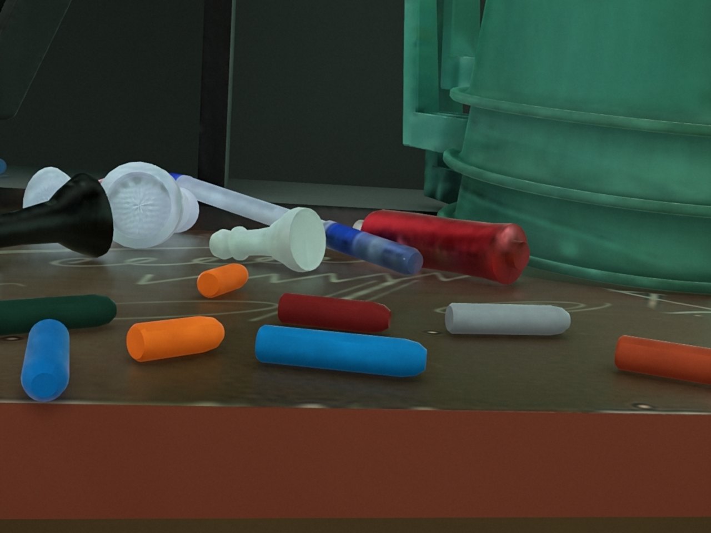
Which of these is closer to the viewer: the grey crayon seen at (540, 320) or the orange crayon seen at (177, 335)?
orange crayon
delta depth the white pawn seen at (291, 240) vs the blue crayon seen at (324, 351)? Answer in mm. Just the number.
108
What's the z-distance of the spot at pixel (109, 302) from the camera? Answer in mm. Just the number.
181
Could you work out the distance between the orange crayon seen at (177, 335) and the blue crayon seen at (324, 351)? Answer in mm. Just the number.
26
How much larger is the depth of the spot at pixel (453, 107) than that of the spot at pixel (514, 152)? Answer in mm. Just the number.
104
